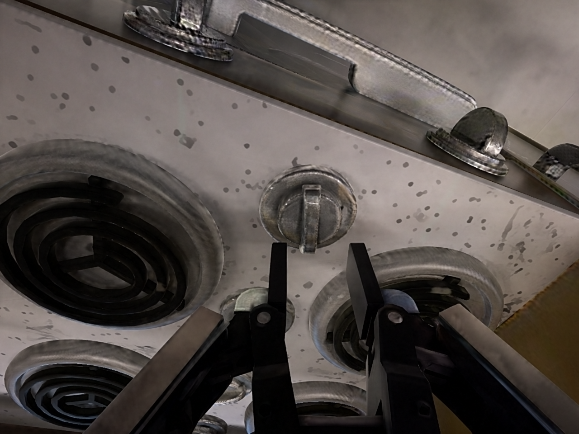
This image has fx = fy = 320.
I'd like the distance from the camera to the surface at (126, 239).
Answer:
about 16.4 cm
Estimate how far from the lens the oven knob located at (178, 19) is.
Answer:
about 15.1 cm
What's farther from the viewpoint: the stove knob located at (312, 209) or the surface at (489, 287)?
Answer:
the surface at (489, 287)
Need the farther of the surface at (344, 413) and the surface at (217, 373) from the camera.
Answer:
the surface at (344, 413)
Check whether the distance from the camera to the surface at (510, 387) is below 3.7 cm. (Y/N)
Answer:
N
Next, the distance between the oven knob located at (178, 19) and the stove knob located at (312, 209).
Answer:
about 11.0 cm
